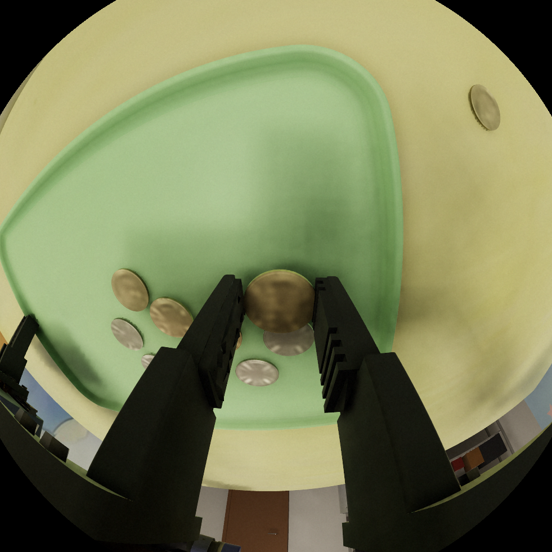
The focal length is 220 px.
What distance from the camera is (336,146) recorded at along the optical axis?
6.5cm

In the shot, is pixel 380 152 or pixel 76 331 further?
pixel 76 331

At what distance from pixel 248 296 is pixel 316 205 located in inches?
1.56

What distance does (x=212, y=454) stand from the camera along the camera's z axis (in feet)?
0.658

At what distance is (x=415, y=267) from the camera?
0.086 metres

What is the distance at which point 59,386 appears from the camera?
18.2 cm

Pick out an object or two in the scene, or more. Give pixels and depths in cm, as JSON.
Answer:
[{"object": "silver token", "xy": [263, 373], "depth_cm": 11.2}, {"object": "coin", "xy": [293, 296], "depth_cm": 6.9}]

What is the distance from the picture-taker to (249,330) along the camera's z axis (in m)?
0.101

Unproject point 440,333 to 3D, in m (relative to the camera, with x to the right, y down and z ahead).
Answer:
(0.099, 0.035, 0.104)

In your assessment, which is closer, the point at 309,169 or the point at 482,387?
the point at 309,169

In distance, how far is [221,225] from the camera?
79mm

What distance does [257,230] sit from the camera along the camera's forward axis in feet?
0.262

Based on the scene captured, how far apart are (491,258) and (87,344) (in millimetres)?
274

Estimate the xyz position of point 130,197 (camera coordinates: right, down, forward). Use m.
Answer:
(-0.061, -0.033, 0.074)

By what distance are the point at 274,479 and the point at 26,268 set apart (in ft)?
1.417

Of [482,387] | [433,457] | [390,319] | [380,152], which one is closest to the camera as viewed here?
[433,457]

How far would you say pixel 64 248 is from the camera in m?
0.085
